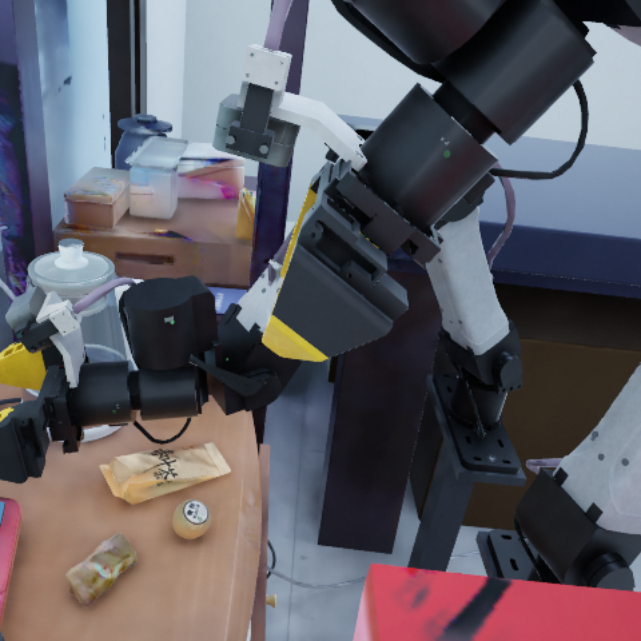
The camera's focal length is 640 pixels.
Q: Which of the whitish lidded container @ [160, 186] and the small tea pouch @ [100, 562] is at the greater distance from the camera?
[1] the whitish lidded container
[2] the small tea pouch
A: 1
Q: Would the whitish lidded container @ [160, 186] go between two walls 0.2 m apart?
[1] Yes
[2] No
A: 1
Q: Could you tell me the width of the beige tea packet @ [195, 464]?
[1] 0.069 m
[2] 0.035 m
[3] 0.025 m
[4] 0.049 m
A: 4
